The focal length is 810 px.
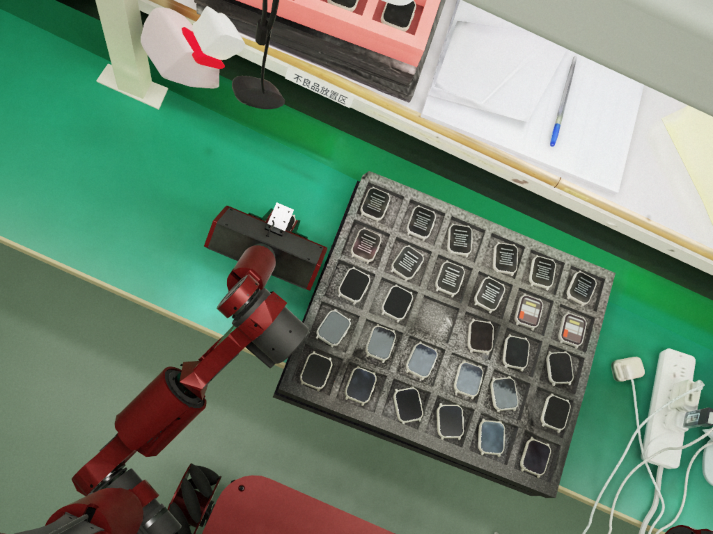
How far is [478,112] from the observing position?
3.672ft

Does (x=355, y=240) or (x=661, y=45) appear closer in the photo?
(x=661, y=45)

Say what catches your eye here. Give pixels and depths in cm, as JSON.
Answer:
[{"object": "smartwatch", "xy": [482, 341], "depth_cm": 122.8}, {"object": "foam tray", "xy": [280, 398], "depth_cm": 121.2}]

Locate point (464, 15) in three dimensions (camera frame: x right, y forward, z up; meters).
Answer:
(0.154, 1.154, 0.357)

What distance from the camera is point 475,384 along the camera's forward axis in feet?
3.961

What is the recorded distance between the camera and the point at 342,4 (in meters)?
1.020

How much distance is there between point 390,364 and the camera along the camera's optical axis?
1.208 m

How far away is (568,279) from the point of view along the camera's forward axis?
1.292 metres

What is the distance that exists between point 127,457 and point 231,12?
60.0 centimetres

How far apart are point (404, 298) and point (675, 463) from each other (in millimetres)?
499

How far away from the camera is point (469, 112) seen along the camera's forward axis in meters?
1.117

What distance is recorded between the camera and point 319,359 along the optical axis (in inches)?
46.51

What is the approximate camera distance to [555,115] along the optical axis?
1.137 meters

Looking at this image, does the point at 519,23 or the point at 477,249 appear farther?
the point at 477,249

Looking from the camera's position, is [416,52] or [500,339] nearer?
[416,52]

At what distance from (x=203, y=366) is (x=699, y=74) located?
31.36 inches

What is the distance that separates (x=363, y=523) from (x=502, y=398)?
0.542m

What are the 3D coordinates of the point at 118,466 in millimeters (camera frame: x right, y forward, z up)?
(-309, 1055, -260)
